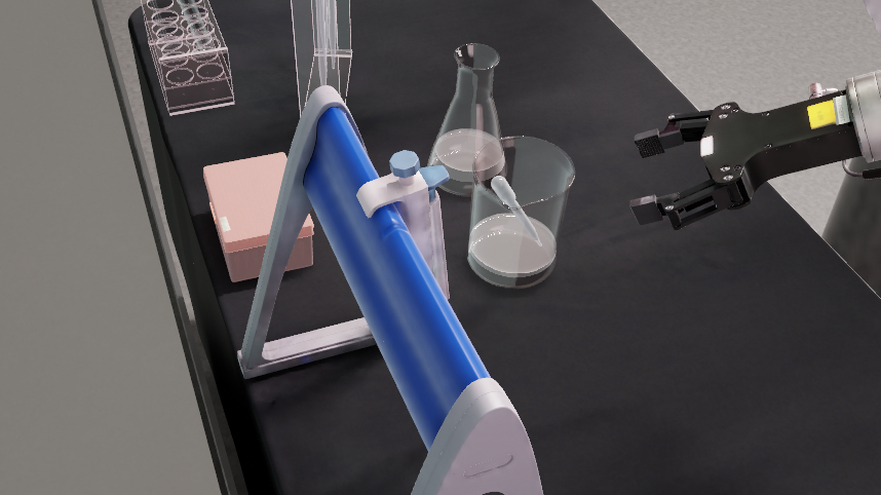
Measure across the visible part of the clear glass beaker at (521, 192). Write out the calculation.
True size ≈ 14.4 cm
Edge pixels: (516, 288), (525, 135)
Apparent size = √((525 − 516)² + (288 − 135)²) = 153 px
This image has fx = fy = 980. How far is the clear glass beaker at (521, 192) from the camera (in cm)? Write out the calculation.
Distance = focal length × true size / apparent size = 980 × 14.4 / 153 = 92.2 cm
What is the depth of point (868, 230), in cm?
121.5
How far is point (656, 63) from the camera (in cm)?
253.3
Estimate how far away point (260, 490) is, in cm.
98.0
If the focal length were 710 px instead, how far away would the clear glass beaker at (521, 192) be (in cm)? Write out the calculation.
Distance = focal length × true size / apparent size = 710 × 14.4 / 153 = 66.8 cm
